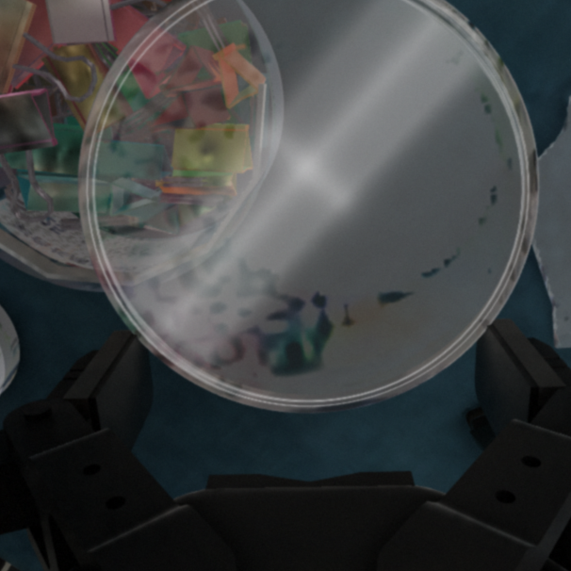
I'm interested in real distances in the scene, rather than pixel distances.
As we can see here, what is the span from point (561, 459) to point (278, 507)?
3.9 cm

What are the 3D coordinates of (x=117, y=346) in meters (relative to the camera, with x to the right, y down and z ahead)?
(-0.039, 0.014, 0.138)

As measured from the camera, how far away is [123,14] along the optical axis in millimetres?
160

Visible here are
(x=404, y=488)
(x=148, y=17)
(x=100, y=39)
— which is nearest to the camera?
(x=404, y=488)

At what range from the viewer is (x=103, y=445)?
0.089 meters

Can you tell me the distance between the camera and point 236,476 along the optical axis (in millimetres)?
92

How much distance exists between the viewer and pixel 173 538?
0.067m

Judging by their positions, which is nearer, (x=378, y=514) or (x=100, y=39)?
(x=378, y=514)

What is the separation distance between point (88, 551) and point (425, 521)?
3.8 centimetres

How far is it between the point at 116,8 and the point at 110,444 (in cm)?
11.9

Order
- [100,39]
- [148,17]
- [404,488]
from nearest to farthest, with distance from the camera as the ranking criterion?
[404,488] → [100,39] → [148,17]

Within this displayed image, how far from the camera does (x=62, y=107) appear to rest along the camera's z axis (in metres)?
0.186

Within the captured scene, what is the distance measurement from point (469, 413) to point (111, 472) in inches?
7.49

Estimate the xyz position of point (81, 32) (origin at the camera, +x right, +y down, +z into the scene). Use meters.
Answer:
(-0.053, -0.066, 0.154)

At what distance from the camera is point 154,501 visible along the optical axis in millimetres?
76

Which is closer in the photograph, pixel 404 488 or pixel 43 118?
pixel 404 488

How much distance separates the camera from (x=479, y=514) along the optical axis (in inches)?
2.81

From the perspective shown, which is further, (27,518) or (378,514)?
(27,518)

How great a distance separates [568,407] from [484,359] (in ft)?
0.132

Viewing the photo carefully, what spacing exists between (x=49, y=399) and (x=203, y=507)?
0.149 feet

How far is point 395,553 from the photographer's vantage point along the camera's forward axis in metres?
0.063

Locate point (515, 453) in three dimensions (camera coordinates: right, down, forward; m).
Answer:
(0.032, 0.023, 0.082)

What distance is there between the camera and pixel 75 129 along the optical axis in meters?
0.184
